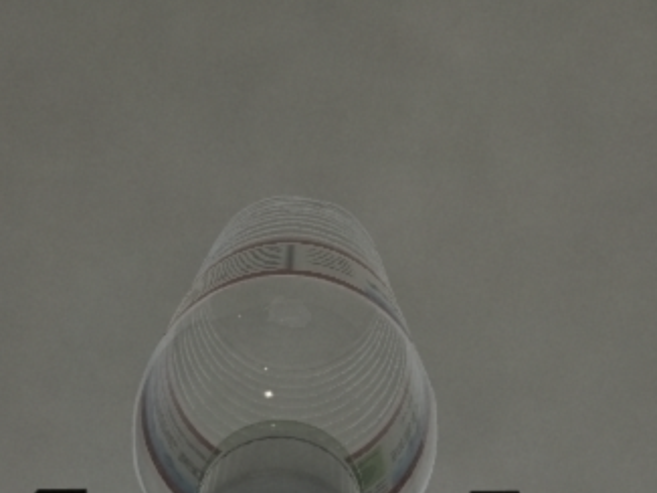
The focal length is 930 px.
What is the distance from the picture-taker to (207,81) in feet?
1.063

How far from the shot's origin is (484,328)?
1.124ft

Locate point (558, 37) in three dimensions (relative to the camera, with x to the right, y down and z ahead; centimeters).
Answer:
(7.9, -7.1, 32.4)

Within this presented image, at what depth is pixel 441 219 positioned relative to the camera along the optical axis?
335 mm

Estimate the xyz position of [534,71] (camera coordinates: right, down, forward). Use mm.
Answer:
(71, -60, 326)

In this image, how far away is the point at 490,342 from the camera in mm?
344

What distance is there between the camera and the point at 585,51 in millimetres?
326

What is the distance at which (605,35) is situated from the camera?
1.065 feet

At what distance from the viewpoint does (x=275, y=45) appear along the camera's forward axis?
1.058ft

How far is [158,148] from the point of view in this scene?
0.328 metres

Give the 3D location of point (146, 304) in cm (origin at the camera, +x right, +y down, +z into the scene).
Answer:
(-6.7, 2.1, 33.8)

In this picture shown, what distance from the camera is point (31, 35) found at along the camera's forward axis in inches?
12.58
